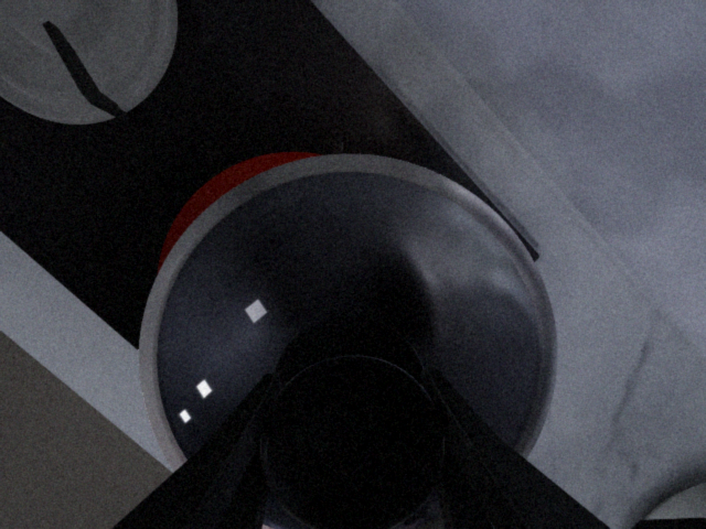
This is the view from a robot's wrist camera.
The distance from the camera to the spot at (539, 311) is 11.8 cm.
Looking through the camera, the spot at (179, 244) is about 11.1 cm away.
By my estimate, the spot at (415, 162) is 29.6 cm from the camera.
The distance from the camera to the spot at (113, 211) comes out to 29.4 cm.
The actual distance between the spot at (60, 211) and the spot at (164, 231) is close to 11.8 cm.
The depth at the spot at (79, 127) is 28.4 cm.
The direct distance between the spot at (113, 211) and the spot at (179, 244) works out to 27.6 cm.
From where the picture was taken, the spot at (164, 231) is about 29.8 cm away.
